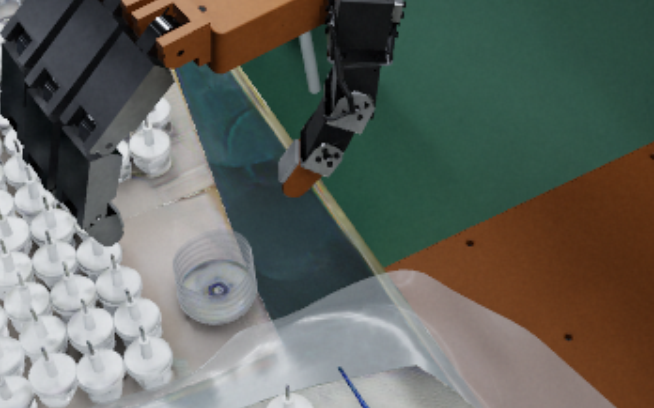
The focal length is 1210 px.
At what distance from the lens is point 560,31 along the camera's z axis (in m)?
2.212

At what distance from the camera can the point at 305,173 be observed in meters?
0.785

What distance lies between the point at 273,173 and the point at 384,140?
1022mm

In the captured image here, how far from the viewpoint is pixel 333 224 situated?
3.313 feet

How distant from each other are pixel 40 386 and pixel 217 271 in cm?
16.5

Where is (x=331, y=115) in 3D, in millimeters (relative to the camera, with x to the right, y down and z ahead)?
(3, -54, 738)

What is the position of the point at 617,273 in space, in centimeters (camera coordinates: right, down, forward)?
(35.5, 8.5, 148.6)

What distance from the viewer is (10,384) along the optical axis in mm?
888

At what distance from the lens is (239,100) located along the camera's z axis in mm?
1106

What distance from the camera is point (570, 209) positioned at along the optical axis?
155.3 centimetres

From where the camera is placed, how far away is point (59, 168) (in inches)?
28.66

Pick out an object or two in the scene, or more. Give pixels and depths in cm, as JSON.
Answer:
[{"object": "clear plastic pot", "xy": [205, 267], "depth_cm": 96.9}]

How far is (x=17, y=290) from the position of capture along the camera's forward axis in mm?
942

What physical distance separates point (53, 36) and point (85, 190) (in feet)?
0.306
